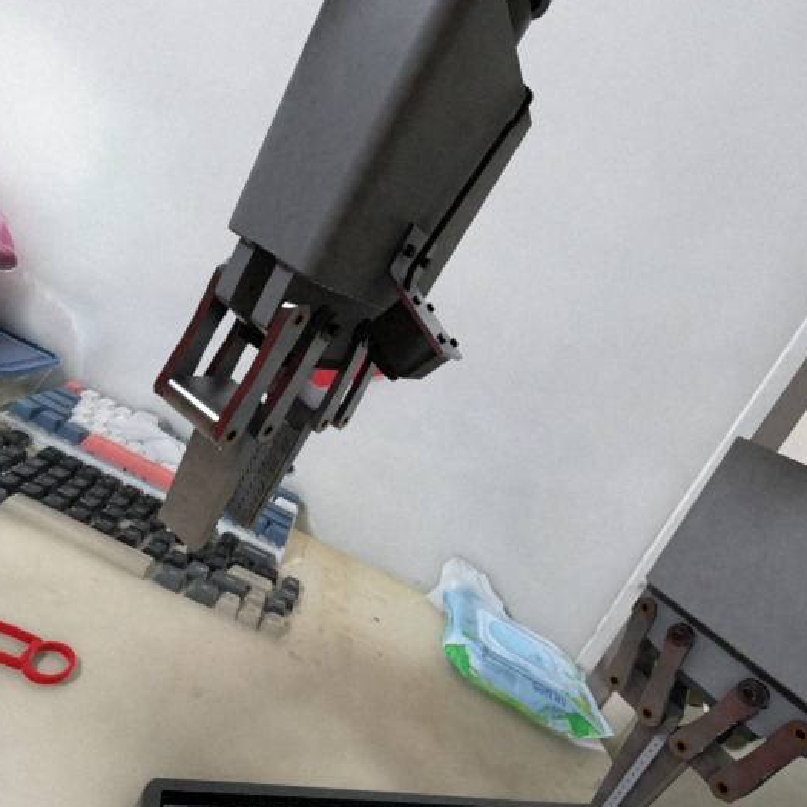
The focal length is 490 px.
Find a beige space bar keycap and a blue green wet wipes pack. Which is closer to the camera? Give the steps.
Beige space bar keycap: at (52, 517), depth ~ 37.4 cm
Blue green wet wipes pack: at (480, 651), depth ~ 48.3 cm
Compare the depths: 37.4 < 48.3
Answer: beige space bar keycap
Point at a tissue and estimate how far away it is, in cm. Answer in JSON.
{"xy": [464, 579], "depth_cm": 58.2}
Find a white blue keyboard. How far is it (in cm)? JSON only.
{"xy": [51, 418], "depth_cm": 46.1}
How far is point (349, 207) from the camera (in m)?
0.139
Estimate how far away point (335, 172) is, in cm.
13.8
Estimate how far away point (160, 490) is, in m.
0.474
